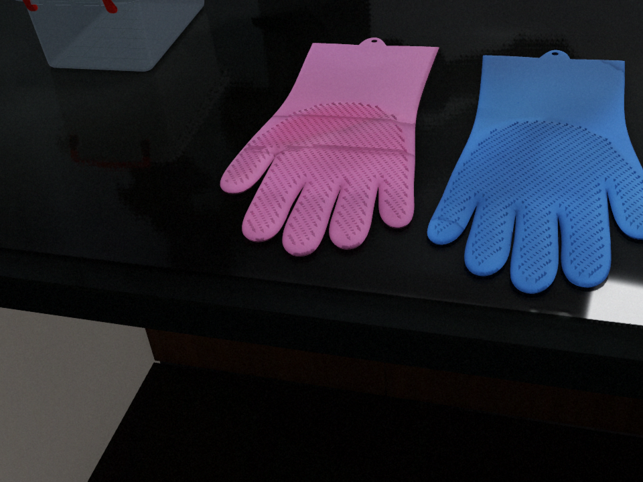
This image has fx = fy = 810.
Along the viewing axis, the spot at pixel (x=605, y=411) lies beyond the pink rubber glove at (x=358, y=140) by 69.0 cm.
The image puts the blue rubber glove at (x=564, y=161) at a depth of 61.2 cm.
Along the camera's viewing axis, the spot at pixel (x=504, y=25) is 82.1 cm out.
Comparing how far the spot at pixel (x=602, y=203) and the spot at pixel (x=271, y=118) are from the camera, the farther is the spot at pixel (x=271, y=118).
